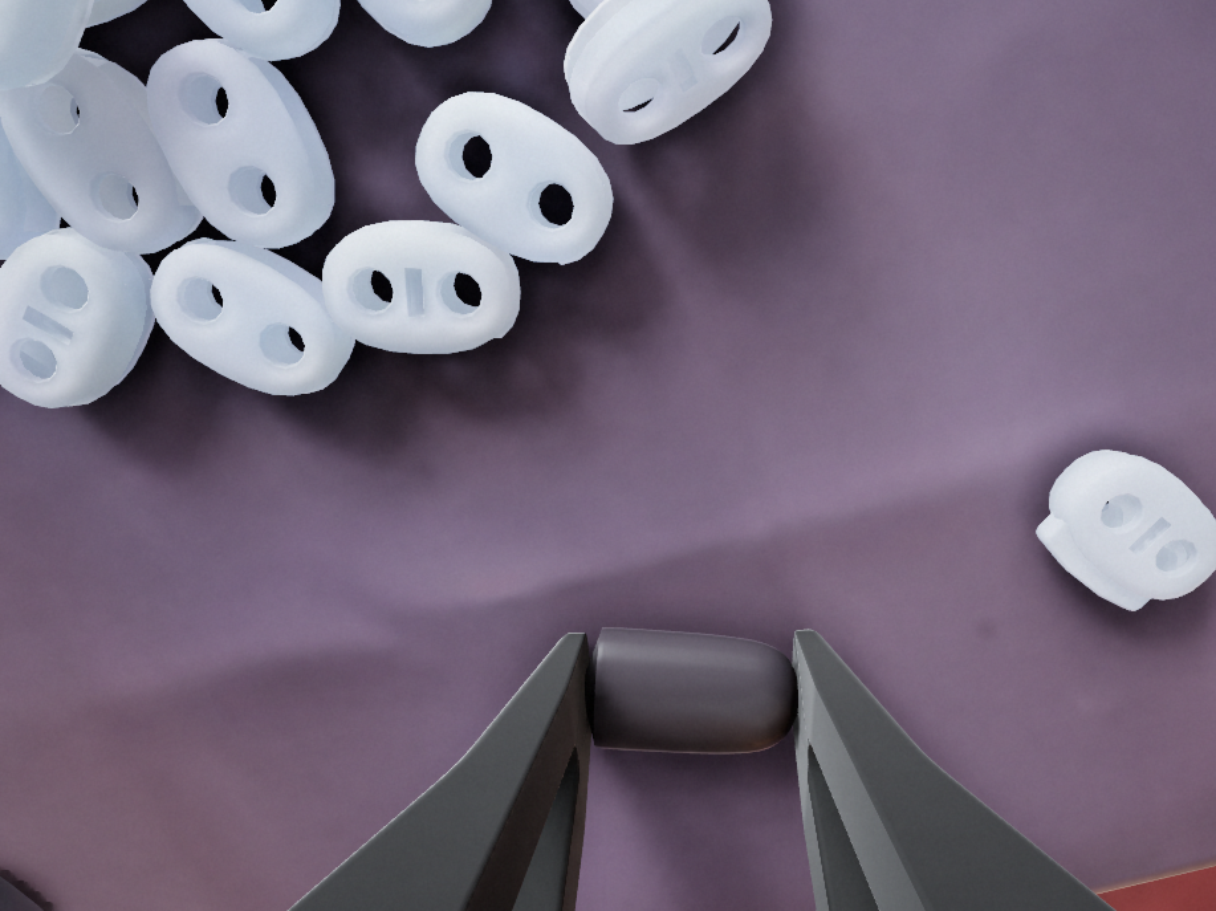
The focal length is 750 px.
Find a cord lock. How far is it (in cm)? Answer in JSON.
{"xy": [1127, 535], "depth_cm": 9.6}
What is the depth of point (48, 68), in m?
0.08
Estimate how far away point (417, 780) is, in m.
0.12
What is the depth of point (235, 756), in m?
0.12
